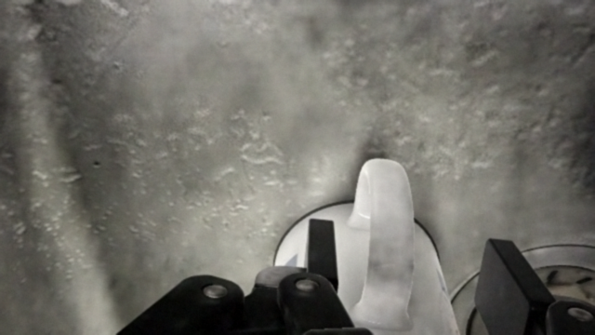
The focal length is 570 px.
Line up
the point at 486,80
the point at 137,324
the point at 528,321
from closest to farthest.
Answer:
the point at 137,324 < the point at 528,321 < the point at 486,80

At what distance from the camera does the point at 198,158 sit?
10.15 inches

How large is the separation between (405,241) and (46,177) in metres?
0.171

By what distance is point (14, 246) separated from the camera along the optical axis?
0.265m

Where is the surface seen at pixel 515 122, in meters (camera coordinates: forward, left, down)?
(0.242, -0.093, -0.019)

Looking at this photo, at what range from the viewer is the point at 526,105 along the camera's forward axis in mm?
238

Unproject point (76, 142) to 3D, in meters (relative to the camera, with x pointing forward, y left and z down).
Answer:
(0.258, 0.101, -0.011)

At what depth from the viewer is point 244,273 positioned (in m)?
0.287

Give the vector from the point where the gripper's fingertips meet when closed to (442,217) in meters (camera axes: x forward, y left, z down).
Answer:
(0.101, -0.037, -0.003)

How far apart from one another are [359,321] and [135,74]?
0.454 feet

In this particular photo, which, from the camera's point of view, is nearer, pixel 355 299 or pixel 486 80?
pixel 355 299

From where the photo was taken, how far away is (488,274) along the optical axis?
6.16 inches

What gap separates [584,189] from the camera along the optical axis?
25.5 centimetres

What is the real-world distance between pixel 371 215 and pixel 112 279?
16.2 centimetres

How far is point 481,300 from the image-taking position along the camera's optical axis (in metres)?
0.160

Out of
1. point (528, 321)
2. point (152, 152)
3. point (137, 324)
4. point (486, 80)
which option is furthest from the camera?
point (152, 152)

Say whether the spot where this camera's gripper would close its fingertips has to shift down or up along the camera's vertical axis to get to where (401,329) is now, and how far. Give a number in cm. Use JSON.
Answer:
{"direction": "down", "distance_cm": 2.8}

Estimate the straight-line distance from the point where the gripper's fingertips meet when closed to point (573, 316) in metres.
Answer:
0.056

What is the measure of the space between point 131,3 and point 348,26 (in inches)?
3.46

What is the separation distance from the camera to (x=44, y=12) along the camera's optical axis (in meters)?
0.232

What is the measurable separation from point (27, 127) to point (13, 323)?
3.77 inches

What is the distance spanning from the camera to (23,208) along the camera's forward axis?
0.862ft

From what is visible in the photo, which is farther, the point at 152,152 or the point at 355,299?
the point at 152,152

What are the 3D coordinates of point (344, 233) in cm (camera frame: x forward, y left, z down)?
(24.1, -2.0, 2.8)

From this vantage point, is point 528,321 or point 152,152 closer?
point 528,321

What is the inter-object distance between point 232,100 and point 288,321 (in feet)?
0.492

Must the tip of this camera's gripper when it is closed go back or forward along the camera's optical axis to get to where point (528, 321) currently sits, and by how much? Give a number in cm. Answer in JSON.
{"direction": "back", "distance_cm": 3.9}
